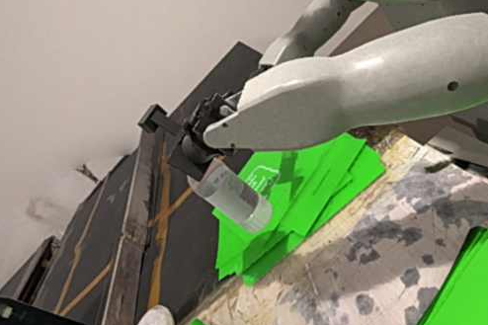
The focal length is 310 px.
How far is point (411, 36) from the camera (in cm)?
32.8
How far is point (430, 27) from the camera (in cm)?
32.5
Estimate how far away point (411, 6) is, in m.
0.567
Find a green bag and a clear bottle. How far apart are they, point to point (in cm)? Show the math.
Green bag: at (304, 220), depth ≈ 75.4 cm
Clear bottle: at (244, 208), depth ≈ 64.5 cm
Offset in the image plane ≈ 15.2 cm
Depth offset = 75.4 − 64.5 = 10.9 cm
Distance = √(offset in the image plane² + depth offset²) = √(15.2² + 10.9²) = 18.7 cm
